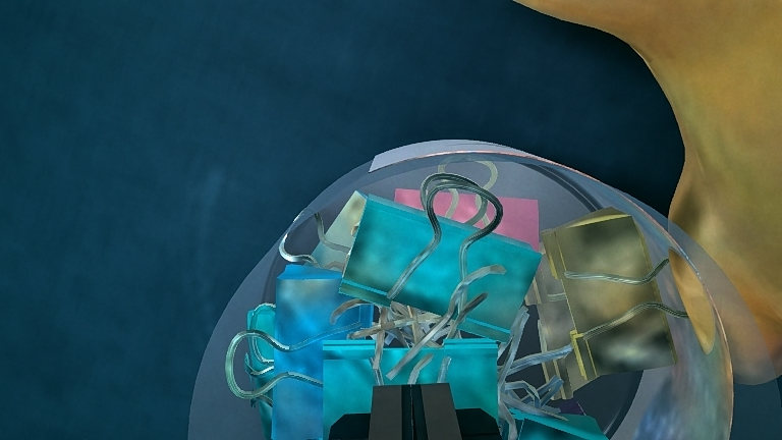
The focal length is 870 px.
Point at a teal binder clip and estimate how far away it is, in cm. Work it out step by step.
Pixel: (429, 269)
Opposite edges: (360, 222), (534, 275)
Size in pixels = √((534 - 360)² + (275 - 222)²) = 182 px
Actual size ≈ 3.2 cm
Depth = focal length · actual size / size in pixels = 870 · 3.2 / 182 = 15.3 cm
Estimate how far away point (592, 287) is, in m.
0.176
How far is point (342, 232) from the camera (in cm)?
19.5
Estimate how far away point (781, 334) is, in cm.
15.7
